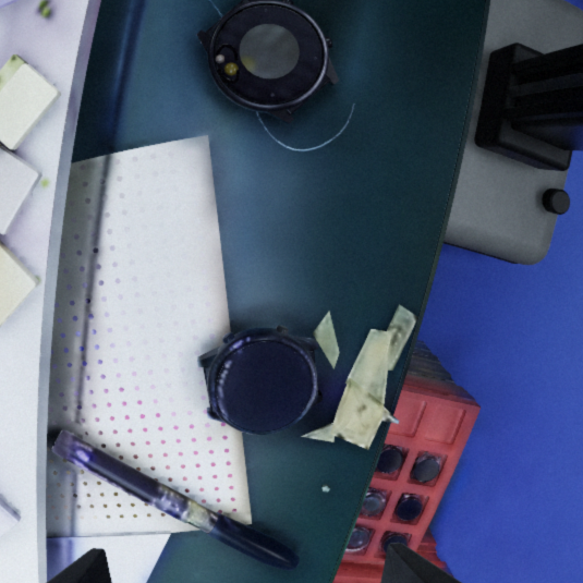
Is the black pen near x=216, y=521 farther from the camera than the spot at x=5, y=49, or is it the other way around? the black pen near x=216, y=521
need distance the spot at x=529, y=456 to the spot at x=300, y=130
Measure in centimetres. about 117 centimetres
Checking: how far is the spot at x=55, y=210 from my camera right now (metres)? about 0.15 metres
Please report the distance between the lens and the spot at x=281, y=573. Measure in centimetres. about 27 centimetres
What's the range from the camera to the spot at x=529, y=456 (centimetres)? about 114 centimetres
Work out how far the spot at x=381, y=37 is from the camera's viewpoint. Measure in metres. about 0.21 metres
